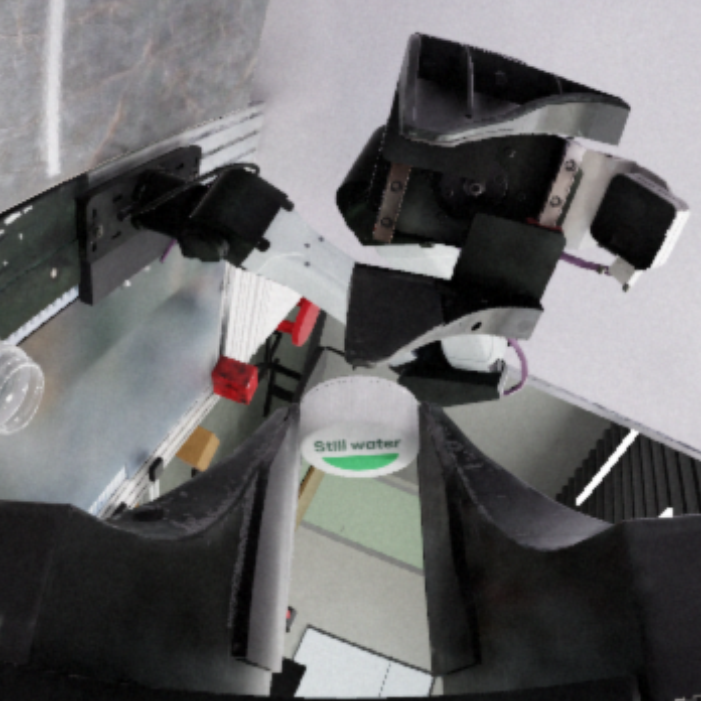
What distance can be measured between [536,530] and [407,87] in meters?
0.163

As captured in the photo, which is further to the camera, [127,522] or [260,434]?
[260,434]

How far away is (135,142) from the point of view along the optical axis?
525 mm

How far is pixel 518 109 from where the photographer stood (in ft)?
0.618

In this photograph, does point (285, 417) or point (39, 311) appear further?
point (39, 311)

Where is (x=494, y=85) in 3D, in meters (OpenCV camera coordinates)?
(0.061, -0.114, 0.218)

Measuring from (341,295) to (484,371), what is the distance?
154mm

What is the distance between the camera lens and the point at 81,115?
429mm

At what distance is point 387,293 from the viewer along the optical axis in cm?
25.6

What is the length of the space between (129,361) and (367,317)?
551 mm

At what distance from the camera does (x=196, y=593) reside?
0.205ft

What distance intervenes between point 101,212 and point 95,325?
0.155 meters

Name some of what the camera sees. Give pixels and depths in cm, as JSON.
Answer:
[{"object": "white bottle cap", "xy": [331, 422], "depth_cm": 13.2}]

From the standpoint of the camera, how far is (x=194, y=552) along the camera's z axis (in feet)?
0.203

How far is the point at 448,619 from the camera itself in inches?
3.64

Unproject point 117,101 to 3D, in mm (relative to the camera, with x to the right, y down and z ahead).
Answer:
(-219, -236, 467)

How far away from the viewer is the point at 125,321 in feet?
2.144

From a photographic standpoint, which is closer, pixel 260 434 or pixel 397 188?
pixel 260 434
